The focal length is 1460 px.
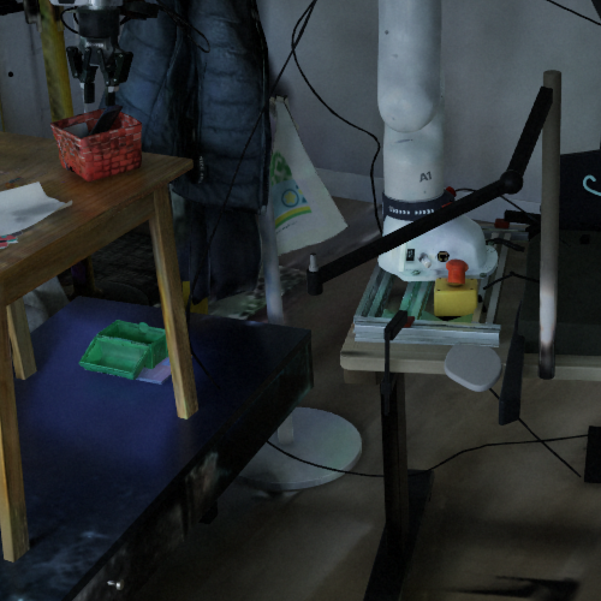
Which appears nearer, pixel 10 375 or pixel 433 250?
pixel 10 375

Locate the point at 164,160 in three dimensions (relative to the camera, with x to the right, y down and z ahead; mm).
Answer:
(-255, -261, 2727)

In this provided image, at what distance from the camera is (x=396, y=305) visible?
269.0cm

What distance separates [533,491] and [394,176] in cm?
104.2

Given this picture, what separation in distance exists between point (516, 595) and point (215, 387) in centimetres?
75.2

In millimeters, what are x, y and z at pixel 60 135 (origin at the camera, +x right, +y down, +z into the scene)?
(-437, -301, 2661)

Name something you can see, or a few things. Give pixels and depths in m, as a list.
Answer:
- emergency stop button [448,303]: 2.596 m
- green box [134,353]: 3.109 m
- white paper sheet [15,214]: 2.506 m
- red woven basket [83,158]: 2.612 m
- white tote bag [298,207]: 3.309 m

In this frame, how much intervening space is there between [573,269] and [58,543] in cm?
104.2

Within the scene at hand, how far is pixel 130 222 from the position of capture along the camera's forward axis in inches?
103.97

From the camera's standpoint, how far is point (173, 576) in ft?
10.25

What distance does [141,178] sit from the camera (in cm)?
264.5

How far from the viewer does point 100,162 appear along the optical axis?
8.626ft

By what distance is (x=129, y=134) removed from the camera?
8.663 feet

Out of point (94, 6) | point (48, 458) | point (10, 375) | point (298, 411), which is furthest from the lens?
point (298, 411)

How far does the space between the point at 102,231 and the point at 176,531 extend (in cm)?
60.0

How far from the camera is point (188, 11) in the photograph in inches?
119.16

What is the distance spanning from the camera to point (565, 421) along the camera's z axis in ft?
11.93

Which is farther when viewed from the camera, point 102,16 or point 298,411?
point 298,411
